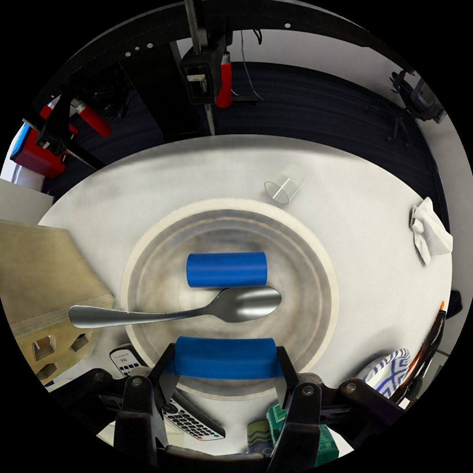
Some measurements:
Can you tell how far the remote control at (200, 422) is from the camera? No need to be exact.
12 cm.

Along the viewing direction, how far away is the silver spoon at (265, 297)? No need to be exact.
14 cm.

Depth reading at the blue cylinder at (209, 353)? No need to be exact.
8 cm.

